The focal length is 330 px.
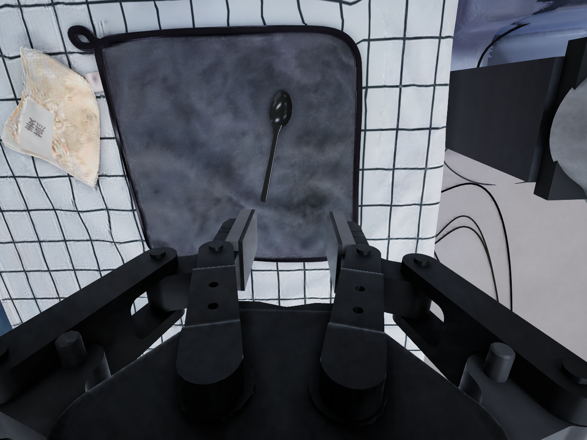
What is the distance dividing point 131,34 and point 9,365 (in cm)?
38.7

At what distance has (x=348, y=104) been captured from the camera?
37.2cm

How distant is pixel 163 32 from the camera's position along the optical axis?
35.2 cm

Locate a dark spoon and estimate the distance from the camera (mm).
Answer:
[281,104], 375 mm

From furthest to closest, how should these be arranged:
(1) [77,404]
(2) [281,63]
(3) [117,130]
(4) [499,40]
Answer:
(4) [499,40] > (3) [117,130] > (2) [281,63] > (1) [77,404]

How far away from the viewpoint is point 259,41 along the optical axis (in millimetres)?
353

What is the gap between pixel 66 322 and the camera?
79mm

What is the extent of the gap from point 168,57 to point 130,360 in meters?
0.36

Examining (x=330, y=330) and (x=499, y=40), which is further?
(x=499, y=40)

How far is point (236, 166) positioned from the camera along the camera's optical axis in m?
0.41

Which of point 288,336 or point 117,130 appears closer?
point 288,336

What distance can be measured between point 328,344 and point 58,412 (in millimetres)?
56

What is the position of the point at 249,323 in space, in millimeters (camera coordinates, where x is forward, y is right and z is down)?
(81, -11, 26)

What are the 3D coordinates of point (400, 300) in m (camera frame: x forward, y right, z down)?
(0.110, 0.036, 0.027)

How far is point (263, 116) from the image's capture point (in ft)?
1.25

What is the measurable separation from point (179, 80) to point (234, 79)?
0.06 m

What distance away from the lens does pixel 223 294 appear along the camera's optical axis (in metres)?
0.08

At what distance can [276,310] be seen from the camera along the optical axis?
0.09m
